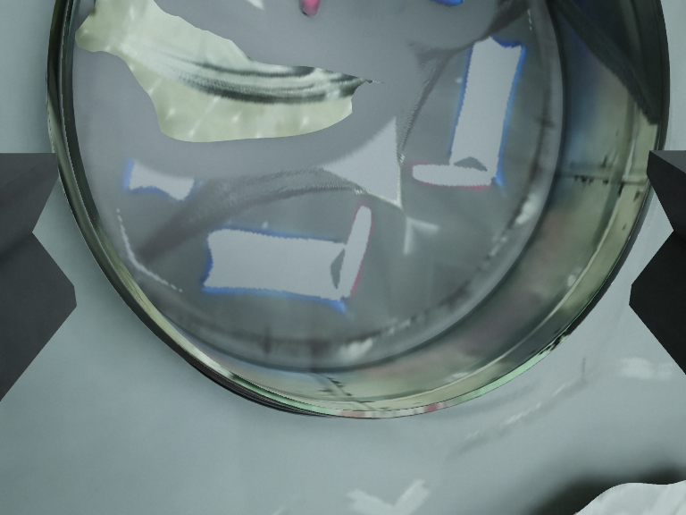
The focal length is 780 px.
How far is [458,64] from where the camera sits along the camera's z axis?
0.29 metres

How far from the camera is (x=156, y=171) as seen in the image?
25.9cm

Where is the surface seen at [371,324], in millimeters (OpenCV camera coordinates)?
(11, 25, 295)

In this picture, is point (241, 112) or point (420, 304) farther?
point (420, 304)

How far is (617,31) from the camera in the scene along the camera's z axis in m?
0.27

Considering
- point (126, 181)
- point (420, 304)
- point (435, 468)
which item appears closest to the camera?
point (126, 181)

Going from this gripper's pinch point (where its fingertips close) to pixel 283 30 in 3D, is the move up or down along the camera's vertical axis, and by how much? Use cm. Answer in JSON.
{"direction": "up", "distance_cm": 7.0}

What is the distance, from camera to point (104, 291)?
0.909 feet

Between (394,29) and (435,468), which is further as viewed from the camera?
(435,468)

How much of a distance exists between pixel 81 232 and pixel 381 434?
0.16 meters

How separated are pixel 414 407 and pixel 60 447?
0.427ft

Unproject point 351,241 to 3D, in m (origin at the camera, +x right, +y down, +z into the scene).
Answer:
(0.003, -0.006, 0.287)

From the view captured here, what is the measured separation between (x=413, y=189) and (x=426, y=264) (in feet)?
0.10

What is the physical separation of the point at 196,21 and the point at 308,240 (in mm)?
84

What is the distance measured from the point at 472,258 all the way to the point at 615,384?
0.11 m

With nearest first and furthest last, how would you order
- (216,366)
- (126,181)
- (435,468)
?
(216,366), (126,181), (435,468)

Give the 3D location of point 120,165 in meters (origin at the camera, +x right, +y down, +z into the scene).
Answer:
(-0.073, -0.030, 0.255)

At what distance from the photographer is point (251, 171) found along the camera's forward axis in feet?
0.89

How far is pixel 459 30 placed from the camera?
0.955 feet

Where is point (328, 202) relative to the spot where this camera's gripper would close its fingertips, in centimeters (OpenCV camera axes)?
(-0.7, -1.2, 17.0)

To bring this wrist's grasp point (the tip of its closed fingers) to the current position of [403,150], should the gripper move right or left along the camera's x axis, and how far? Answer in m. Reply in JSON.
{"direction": "right", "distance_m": 0.021}

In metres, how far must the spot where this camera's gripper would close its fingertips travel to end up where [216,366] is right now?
0.12

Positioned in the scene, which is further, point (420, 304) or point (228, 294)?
point (420, 304)

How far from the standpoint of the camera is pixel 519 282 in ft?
0.98

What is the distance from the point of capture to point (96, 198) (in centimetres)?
25.4

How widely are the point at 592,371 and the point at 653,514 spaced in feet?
0.21

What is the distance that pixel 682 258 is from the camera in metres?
0.10
